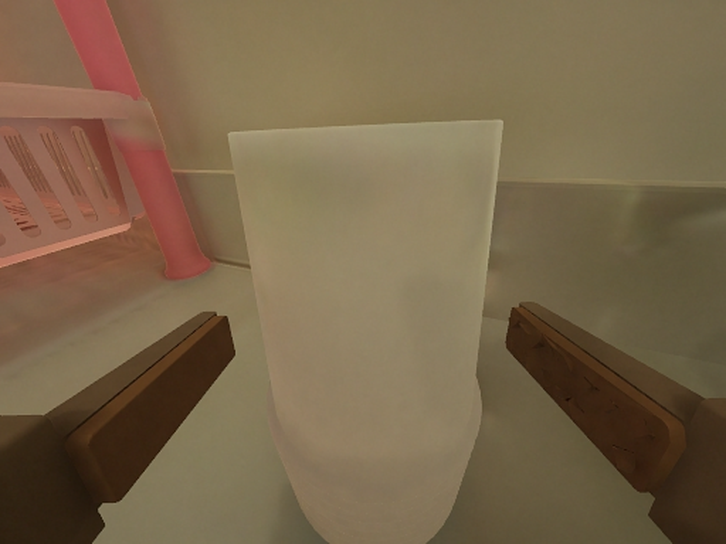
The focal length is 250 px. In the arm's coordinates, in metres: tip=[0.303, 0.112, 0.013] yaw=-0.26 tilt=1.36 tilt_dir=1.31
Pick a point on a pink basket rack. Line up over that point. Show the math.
Pink basket rack: pixel (94, 34)
Where the gripper would land: (373, 464)
Offset right in the image: about -0.169 m
Offset up in the image: about 0.168 m
Image right, in the arm's axes = (cos(yaw), sin(yaw)) = (cos(-0.26), sin(-0.26)) = (0.966, -0.257)
Image up, in the arm's axes = (-sin(yaw), cos(yaw)) = (0.257, 0.966)
Move = offset right * image right + offset up * image up = -0.169 * (0.966, -0.257) + 0.168 * (0.257, 0.966) = (-0.120, 0.206) m
New position = tip + move = (0.303, 0.112) + (-0.120, 0.206) = (0.183, 0.318) m
Distance to move = sqrt((-0.120)^2 + 0.206^2) = 0.238 m
Lined up before the move (within 0.02 m)? 0.238 >= 0.02, so no
